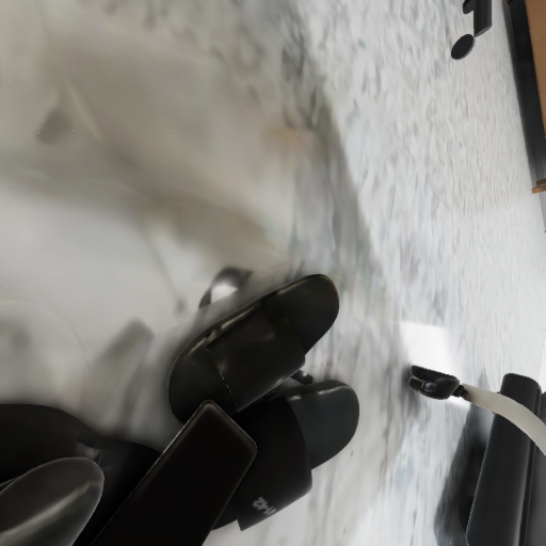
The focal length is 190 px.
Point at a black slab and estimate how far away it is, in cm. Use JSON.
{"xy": [177, 518], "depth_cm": 14.1}
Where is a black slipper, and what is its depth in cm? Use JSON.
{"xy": [278, 476], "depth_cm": 17.8}
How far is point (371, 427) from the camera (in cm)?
32.6
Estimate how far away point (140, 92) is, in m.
0.182
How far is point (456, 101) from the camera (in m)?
0.668
